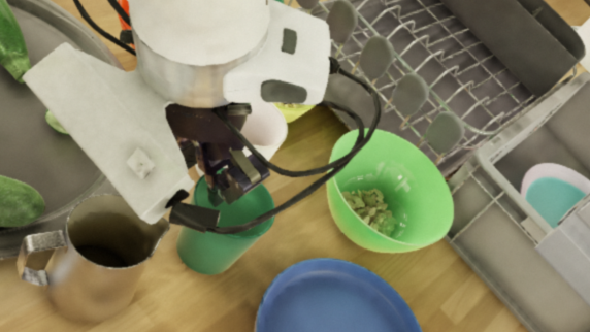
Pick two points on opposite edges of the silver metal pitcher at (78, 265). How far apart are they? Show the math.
Real size ≈ 10.5 cm
Edge pixels: (55, 310), (117, 193)
Size in pixels = √((117 − 55)² + (310 − 193)²) = 132 px
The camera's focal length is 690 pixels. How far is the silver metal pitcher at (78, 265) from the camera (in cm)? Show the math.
Depth = focal length × real size ÷ size in pixels = 690 × 10.5 ÷ 132 = 54.9 cm
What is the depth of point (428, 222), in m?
0.803
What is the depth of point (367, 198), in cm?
81.1
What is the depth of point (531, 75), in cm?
106.7
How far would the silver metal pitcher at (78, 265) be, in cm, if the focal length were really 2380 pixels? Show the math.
Depth = focal length × real size ÷ size in pixels = 2380 × 10.5 ÷ 132 = 189.3 cm
